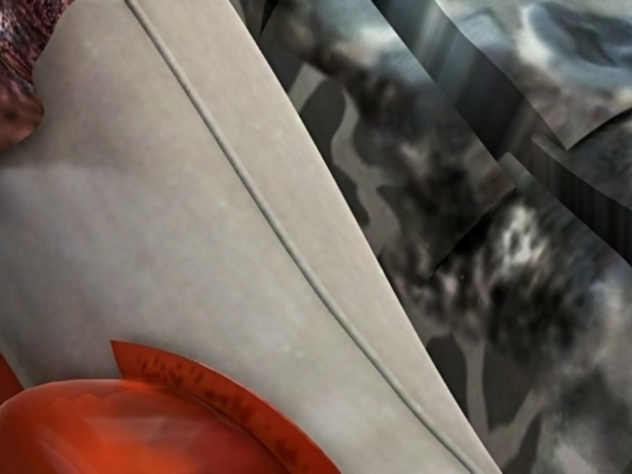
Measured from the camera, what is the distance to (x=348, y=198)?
1.11m

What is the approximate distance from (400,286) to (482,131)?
10.2cm

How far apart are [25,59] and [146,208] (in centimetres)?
8.3

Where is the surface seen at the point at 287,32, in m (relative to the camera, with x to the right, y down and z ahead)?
(-0.016, -0.119, 1.102)

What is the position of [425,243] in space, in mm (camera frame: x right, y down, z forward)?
(62, 4, 1076)

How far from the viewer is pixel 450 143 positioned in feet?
3.43

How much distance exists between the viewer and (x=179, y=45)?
2.718ft

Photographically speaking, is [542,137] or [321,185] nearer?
[321,185]

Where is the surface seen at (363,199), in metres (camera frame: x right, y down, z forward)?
(0.027, -0.022, 1.100)

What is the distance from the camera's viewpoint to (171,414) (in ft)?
2.36

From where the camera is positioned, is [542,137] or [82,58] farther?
[542,137]

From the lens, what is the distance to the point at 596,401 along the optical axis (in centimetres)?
97.6

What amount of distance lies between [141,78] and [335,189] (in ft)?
0.41

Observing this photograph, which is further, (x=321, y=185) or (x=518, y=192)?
(x=518, y=192)

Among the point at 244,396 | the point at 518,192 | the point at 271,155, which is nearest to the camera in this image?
the point at 244,396

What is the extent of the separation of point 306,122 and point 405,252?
0.10 metres

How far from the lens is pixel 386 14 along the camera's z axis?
1125 millimetres

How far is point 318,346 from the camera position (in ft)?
2.53

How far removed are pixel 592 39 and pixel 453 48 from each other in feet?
0.26

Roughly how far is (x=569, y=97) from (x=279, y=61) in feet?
0.58

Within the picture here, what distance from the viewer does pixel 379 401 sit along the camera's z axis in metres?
0.77

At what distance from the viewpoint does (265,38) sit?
3.682 feet

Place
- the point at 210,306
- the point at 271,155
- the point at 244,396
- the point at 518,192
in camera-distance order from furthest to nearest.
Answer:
the point at 518,192 > the point at 271,155 > the point at 210,306 > the point at 244,396
